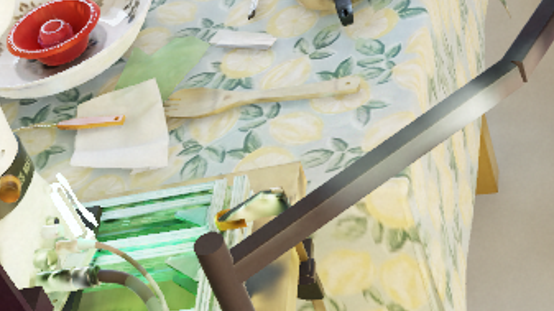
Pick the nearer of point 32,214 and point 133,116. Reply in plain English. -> Point 32,214 is nearer.
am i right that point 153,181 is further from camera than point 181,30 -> no
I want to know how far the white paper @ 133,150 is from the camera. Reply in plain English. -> The depth is 1.70 m.
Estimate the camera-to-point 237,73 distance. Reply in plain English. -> Looks like 1.77 m.
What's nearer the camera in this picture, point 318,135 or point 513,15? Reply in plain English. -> Point 318,135 is in front.
